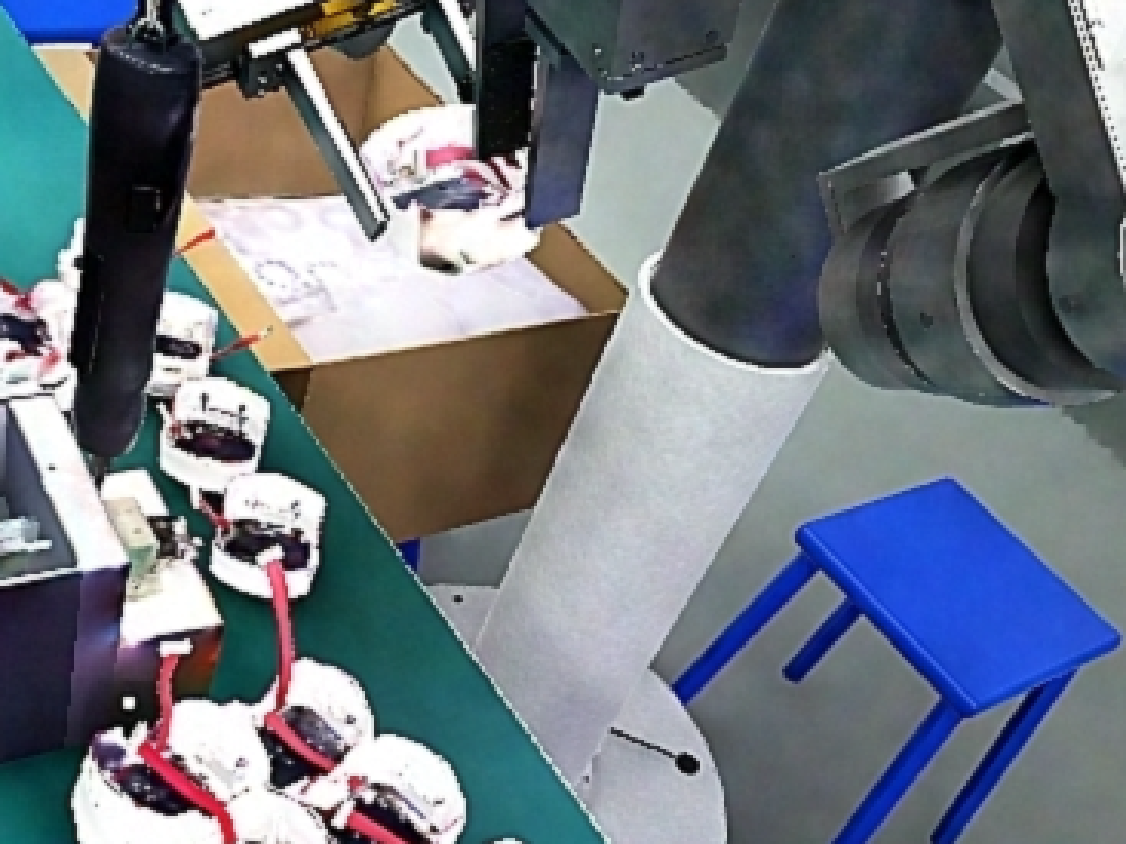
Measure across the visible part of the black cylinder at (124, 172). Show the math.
Real size ≈ 4.0 cm
Endpoints: (86, 168), (186, 179)
Size in pixels = √((186 − 86)² + (179 − 168)²) = 101 px
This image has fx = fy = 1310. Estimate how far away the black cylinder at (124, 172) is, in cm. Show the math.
Depth = focal length × real size ÷ size in pixels = 1310 × 4.0 ÷ 101 = 51.9 cm
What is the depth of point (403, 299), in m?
1.33
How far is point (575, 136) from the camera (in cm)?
48.7
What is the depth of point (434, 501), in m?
1.44
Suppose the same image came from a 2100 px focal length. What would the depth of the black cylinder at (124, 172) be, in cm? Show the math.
Depth = focal length × real size ÷ size in pixels = 2100 × 4.0 ÷ 101 = 83.2 cm
